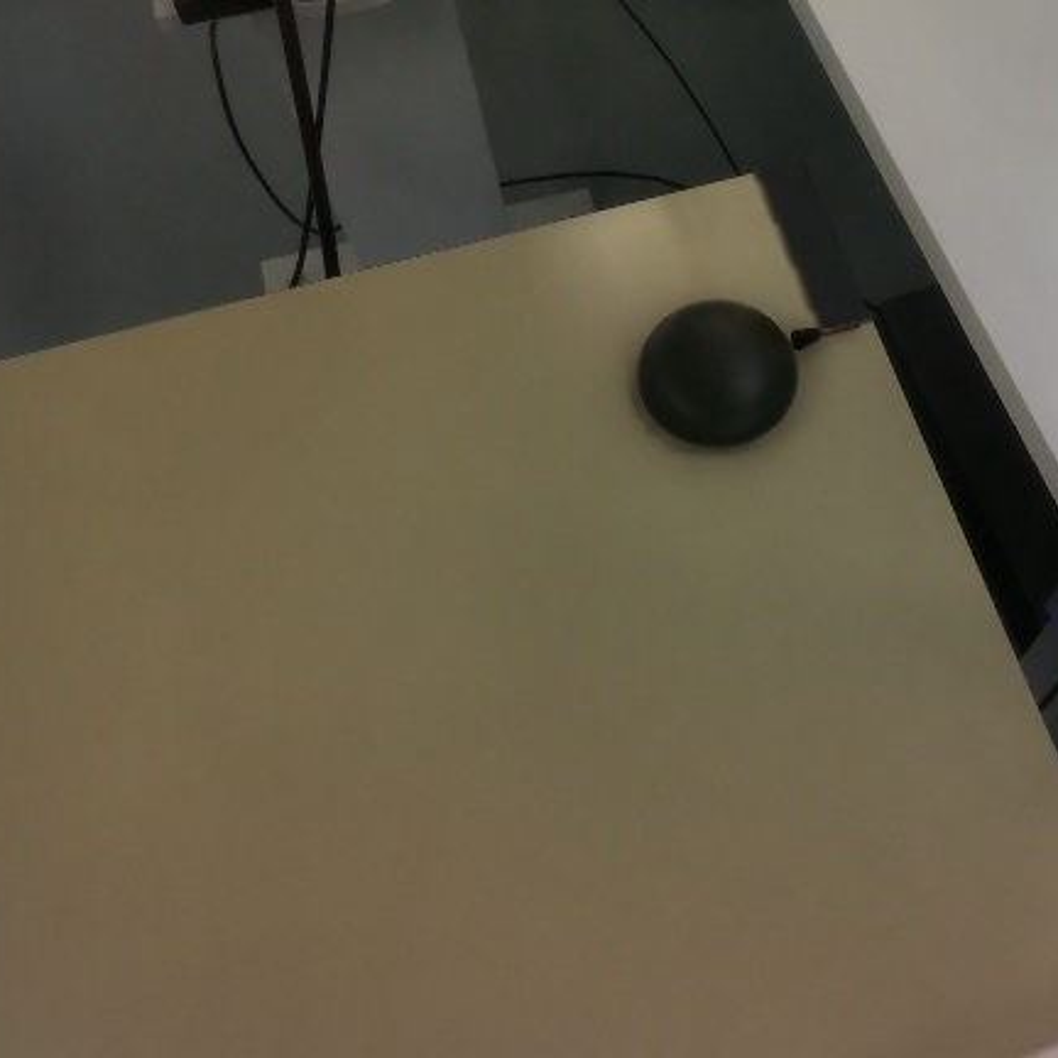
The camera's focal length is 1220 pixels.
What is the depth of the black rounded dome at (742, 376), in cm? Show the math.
Real span ≈ 8.0 cm
Edges: (730, 447), (754, 306)
Span in pixels = sqrt((754 - 730)^2 + (447 - 306)^2) = 143 px
Depth = focal length * real span / span in pixels = 1220 * 8.0 / 143 = 68.3 cm
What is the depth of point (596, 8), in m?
1.713
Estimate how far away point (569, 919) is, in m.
0.550
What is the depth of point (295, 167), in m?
1.602
